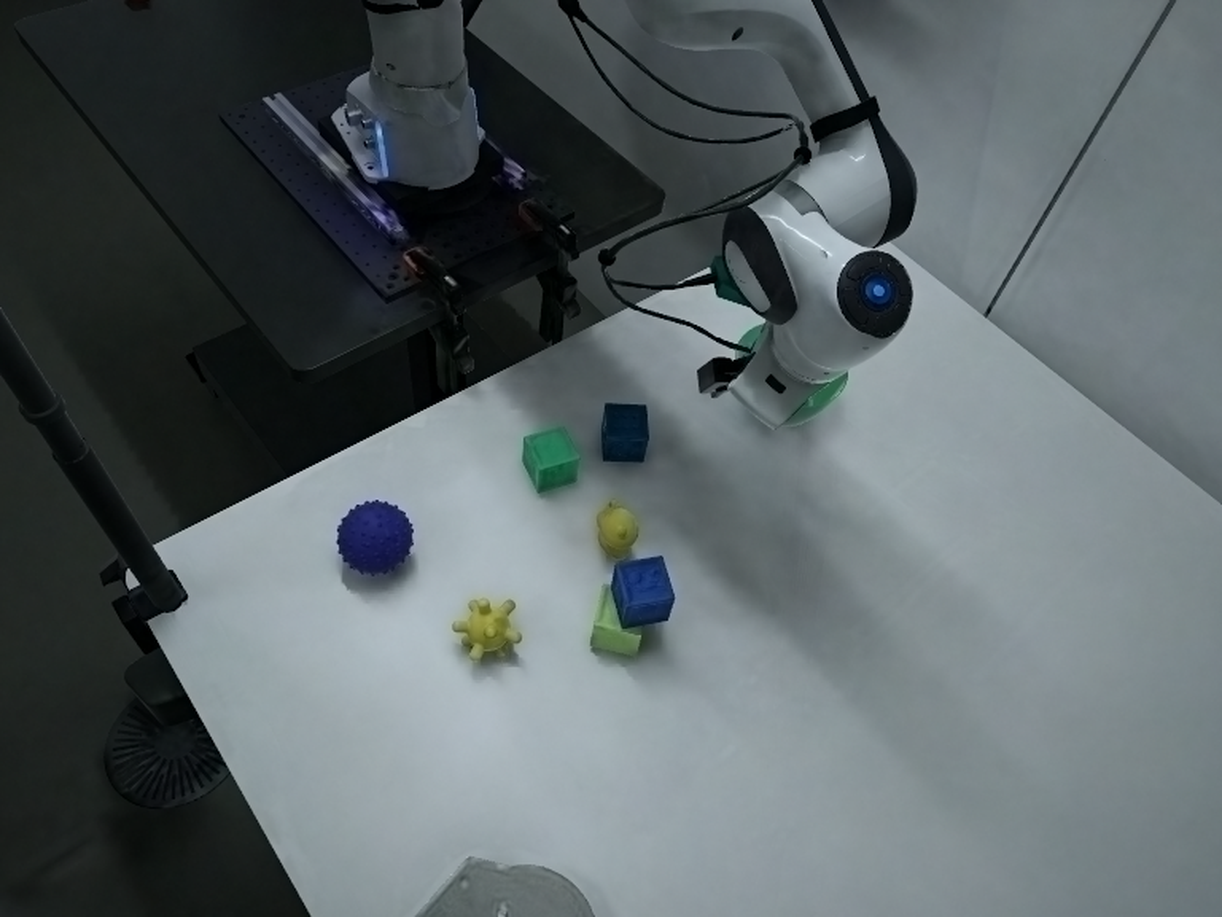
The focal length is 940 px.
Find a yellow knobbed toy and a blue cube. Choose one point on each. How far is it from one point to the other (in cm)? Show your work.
Yellow knobbed toy: pixel (484, 636), depth ≈ 100.6 cm
Blue cube: pixel (635, 597), depth ≈ 98.6 cm
Gap across the image ≈ 16.7 cm
Depth gap = 100.6 - 98.6 = 2.0 cm
Distance = √(gap across the image² + depth gap²) = √(16.7² + 2.0²) = 16.8 cm
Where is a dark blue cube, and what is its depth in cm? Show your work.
Pixel: (616, 444)
Edge pixels: (623, 461), (626, 404)
Apparent size = √((626 - 623)² + (461 - 404)²) = 57 px
Actual size ≈ 7.3 cm
Depth = focal length · actual size / apparent size = 940 · 7.3 / 57 = 120.4 cm
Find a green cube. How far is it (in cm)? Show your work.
Pixel: (546, 467)
Edge pixels: (542, 431), (559, 487)
Apparent size = √((559 - 542)² + (487 - 431)²) = 59 px
Actual size ≈ 7.4 cm
Depth = focal length · actual size / apparent size = 940 · 7.4 / 59 = 117.9 cm
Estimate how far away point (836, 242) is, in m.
0.77
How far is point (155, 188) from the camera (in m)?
1.28
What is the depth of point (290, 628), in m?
1.04
